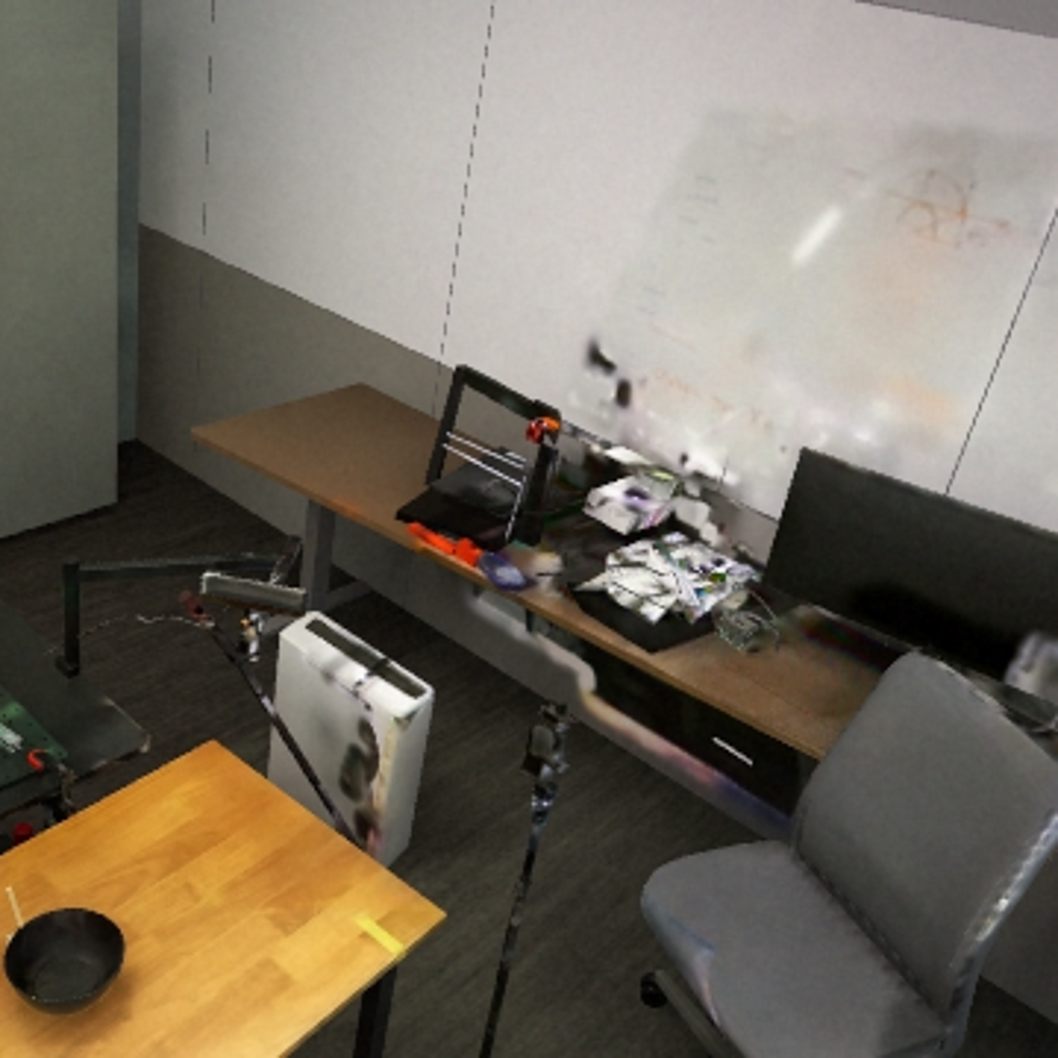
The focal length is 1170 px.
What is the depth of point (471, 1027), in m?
2.655
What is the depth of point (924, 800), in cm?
219.6
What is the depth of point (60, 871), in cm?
192.5
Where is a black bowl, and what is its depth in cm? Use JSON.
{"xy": [42, 971], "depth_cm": 175.1}
